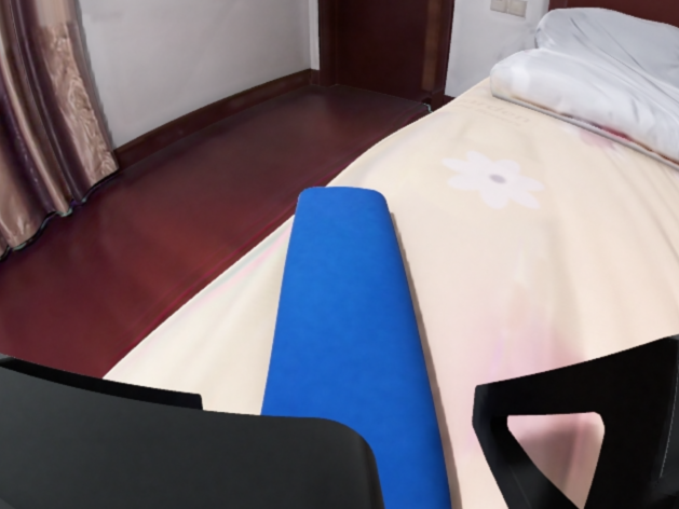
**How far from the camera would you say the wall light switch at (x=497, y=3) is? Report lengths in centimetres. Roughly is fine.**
127 centimetres

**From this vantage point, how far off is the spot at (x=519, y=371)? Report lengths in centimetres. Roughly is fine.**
17 centimetres

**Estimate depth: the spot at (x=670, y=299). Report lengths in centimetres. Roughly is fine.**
20 centimetres

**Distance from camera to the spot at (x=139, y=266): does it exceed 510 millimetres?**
yes

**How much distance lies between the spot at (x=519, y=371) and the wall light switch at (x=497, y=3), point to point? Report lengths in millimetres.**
1791 millimetres

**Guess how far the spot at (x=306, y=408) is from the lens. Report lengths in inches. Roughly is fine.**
5 inches

